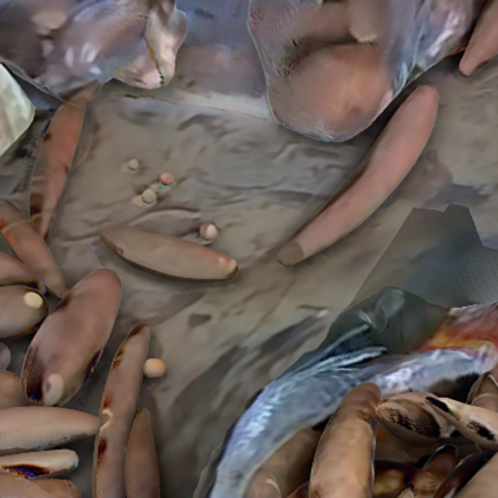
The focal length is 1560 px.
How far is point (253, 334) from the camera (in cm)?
97.5
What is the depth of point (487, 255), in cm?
94.7
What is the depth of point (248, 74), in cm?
111.0
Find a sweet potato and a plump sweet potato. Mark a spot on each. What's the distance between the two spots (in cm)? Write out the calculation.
Sweet potato: at (342, 470), depth ≈ 68.4 cm
Plump sweet potato: at (46, 374), depth ≈ 95.9 cm
Gap in the image plane ≈ 19.2 cm
Depth gap = 95.9 - 68.4 = 27.5 cm
Total distance = √(gap in the image plane² + depth gap²) = √(19.2² + 27.5²) = 33.5 cm
